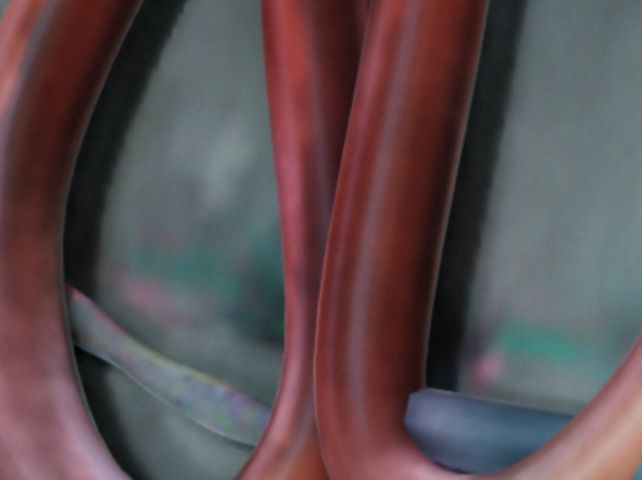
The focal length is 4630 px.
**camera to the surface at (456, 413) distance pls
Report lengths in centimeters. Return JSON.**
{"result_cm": 44.8}

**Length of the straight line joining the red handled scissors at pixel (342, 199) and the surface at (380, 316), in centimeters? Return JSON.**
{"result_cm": 1.3}

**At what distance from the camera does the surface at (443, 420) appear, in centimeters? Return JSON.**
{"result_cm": 44.8}

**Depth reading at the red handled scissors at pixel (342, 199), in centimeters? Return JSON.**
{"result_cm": 45.8}

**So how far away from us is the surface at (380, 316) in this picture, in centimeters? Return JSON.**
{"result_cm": 45.4}

